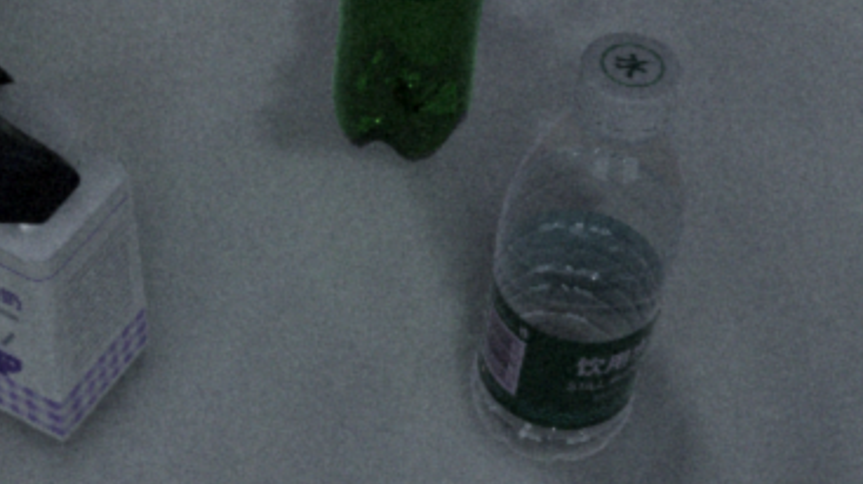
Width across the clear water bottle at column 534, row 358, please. 58 mm
